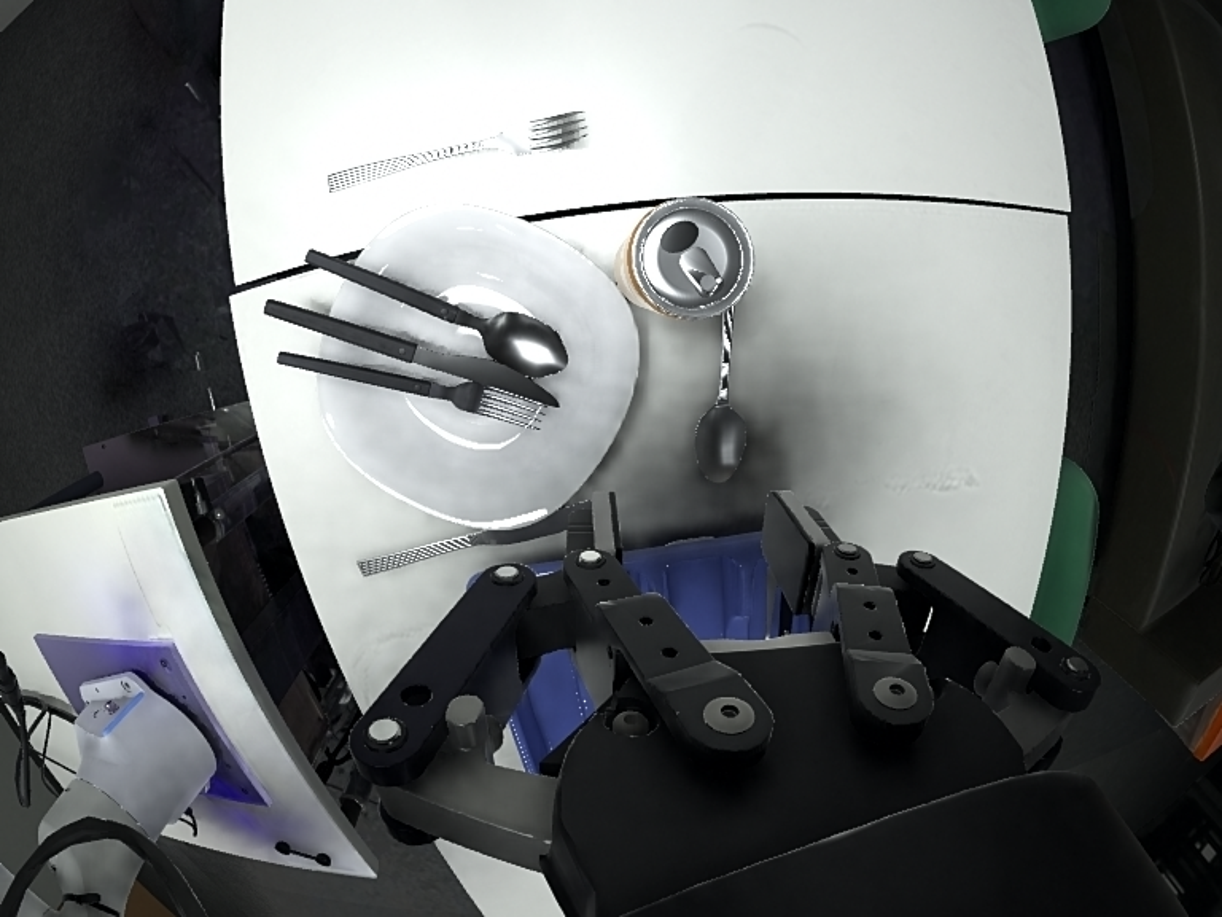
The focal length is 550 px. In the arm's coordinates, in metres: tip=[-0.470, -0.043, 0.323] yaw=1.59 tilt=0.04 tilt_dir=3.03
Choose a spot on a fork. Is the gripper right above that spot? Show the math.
Fork: pixel (471, 395)
Going straight down, the gripper lands at: (631, 383)
Offset right in the image ≈ -0.114 m
Offset up in the image ≈ -0.006 m
Image right, in the arm's axes = (cos(yaw), sin(yaw)) = (cos(1.59), sin(1.59)) = (-0.019, 1.000)
Image up, in the arm's axes = (-sin(yaw), cos(yaw)) = (-1.000, -0.019)
Move = offset right · image right + offset up · image up = -0.114 · (-0.019, 1.000) + (-0.006) · (-1.000, -0.019) = (0.008, -0.114) m
Target = tip + move = (-0.470, -0.043) + (0.008, -0.114) = (-0.462, -0.157) m
Distance to move = √(0.008² + (-0.114)²) = 0.114 m
Lined up (within 0.02 m)? 0.114 ≥ 0.02, so no
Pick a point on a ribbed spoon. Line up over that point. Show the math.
Ribbed spoon: pixel (729, 443)
Going straight down, the gripper lands at: (631, 383)
Offset right in the image ≈ 0.075 m
Offset up in the image ≈ -0.044 m
Image right, in the arm's axes = (cos(yaw), sin(yaw)) = (cos(1.59), sin(1.59)) = (-0.019, 1.000)
Image up, in the arm's axes = (-sin(yaw), cos(yaw)) = (-1.000, -0.019)
Move = offset right · image right + offset up · image up = 0.075 · (-0.019, 1.000) + (-0.044) · (-1.000, -0.019) = (0.043, 0.076) m
Target = tip + move = (-0.470, -0.043) + (0.043, 0.076) = (-0.427, 0.033) m
Distance to move = √(0.043² + 0.076²) = 0.087 m
Lined up already (within 0.02 m)? 0.087 ≥ 0.02, so no
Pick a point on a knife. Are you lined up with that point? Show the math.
Knife: pixel (508, 378)
Going straight down, the gripper lands at: (631, 383)
Offset right in the image ≈ -0.086 m
Offset up in the image ≈ 0.008 m
Image right, in the arm's axes = (cos(yaw), sin(yaw)) = (cos(1.59), sin(1.59)) = (-0.019, 1.000)
Image up, in the arm's axes = (-sin(yaw), cos(yaw)) = (-1.000, -0.019)
Move = offset right · image right + offset up · image up = -0.086 · (-0.019, 1.000) + 0.008 · (-1.000, -0.019) = (-0.006, -0.086) m
Target = tip + move = (-0.470, -0.043) + (-0.006, -0.086) = (-0.476, -0.129) m
Distance to move = √((-0.006)² + (-0.086)²) = 0.086 m
Lined up (within 0.02 m)? 0.086 ≥ 0.02, so no
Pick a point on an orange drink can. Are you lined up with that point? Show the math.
Orange drink can: pixel (686, 250)
Going straight down, the gripper lands at: (631, 383)
Offset right in the image ≈ 0.013 m
Offset up in the image ≈ 0.086 m
Image right, in the arm's axes = (cos(yaw), sin(yaw)) = (cos(1.59), sin(1.59)) = (-0.019, 1.000)
Image up, in the arm's axes = (-sin(yaw), cos(yaw)) = (-1.000, -0.019)
Move = offset right · image right + offset up · image up = 0.013 · (-0.019, 1.000) + 0.086 · (-1.000, -0.019) = (-0.086, 0.011) m
Target = tip + move = (-0.470, -0.043) + (-0.086, 0.011) = (-0.556, -0.032) m
Distance to move = √((-0.086)² + 0.011²) = 0.087 m
Lined up (within 0.02 m)? 0.087 ≥ 0.02, so no
